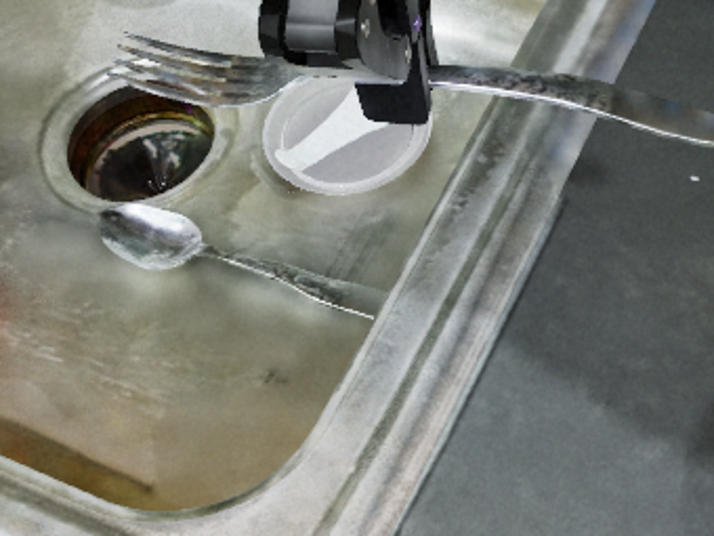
Which is closer: the fork at (683,129), the spoon at (150,242)? fork
Can you estimate how far the spoon at (150,242) is from the spot at (307,207), in cm? Number only. 8.4
The spot at (307,207) — depth, in cm? Number only. 70.5
Compute the depth of the spot at (513,492) in camera coordinates. [cm] Number only. 46.3
Quick one: depth of the spot at (108,24), in cm? Number only. 81.1
depth of the spot at (677,125)
[cm] Number only. 42.2
depth check: the spot at (43,204) beyond the spot at (393,320)? yes
If I'm looking through this camera, how far away is the spot at (362,518), in cm? Number only. 46.0
